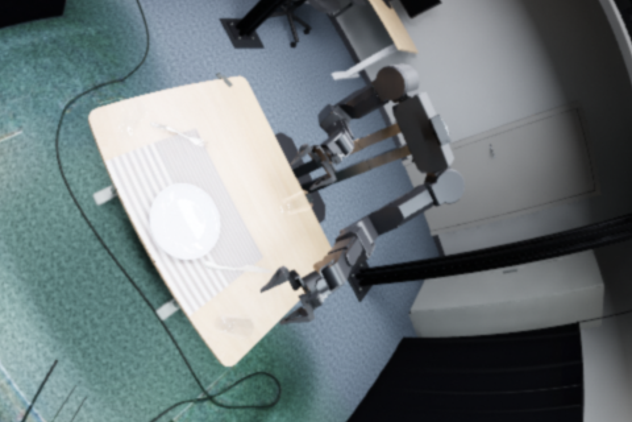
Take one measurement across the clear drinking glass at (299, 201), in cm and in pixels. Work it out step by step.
True span ≈ 11.3 cm
Edge pixels: (279, 208), (311, 198)
Span in pixels = √((311 − 279)² + (208 − 198)²) = 34 px
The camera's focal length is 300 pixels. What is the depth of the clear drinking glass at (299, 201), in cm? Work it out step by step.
Distance from the camera = focal length × true span / span in pixels = 300 × 11.3 / 34 = 99.7 cm
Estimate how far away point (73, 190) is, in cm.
106.3
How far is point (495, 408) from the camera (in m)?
1.413
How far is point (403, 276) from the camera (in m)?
2.103
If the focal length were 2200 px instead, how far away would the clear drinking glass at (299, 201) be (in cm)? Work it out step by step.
Distance from the camera = focal length × true span / span in pixels = 2200 × 11.3 / 34 = 731.2 cm
